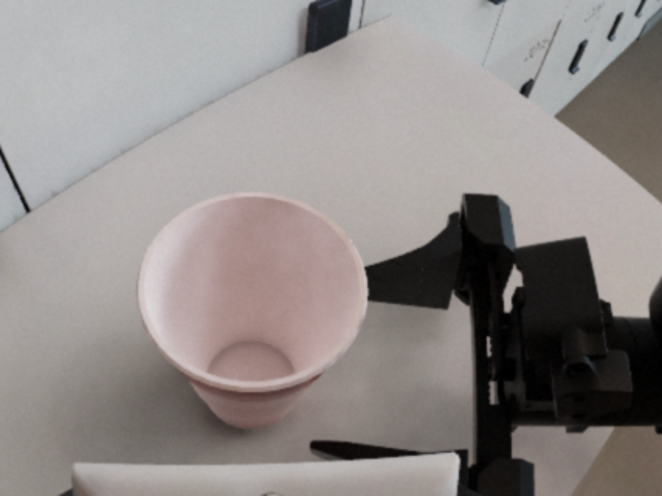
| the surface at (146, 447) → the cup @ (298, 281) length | 0.128 m |
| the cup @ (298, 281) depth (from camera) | 0.276 m |
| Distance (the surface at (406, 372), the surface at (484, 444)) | 0.096 m |
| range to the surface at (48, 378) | 0.293 m |
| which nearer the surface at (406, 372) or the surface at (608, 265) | The surface at (406, 372) |
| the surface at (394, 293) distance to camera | 0.302 m |
